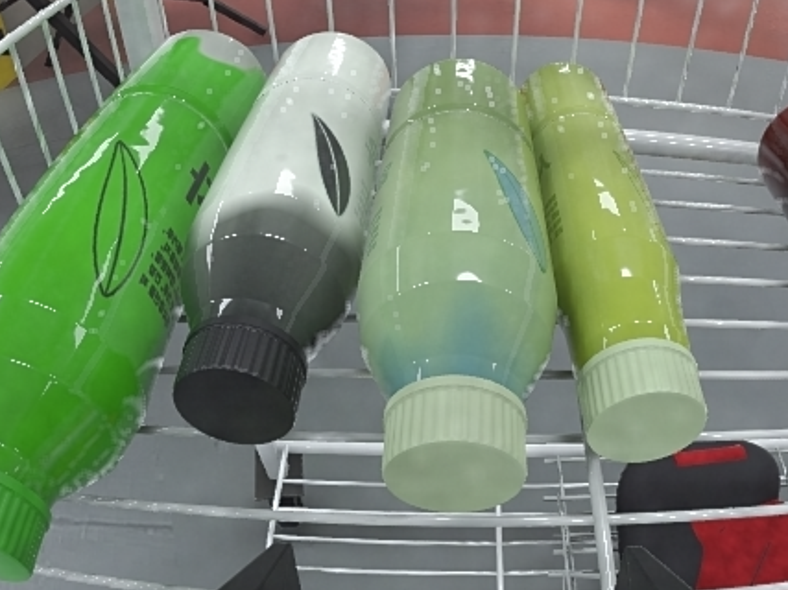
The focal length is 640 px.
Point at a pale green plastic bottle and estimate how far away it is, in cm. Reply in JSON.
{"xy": [475, 148], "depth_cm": 17.5}
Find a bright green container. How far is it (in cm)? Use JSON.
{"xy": [54, 323], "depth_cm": 12.3}
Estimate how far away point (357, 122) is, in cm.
20.3
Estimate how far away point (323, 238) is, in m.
0.161
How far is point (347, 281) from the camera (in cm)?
17.0
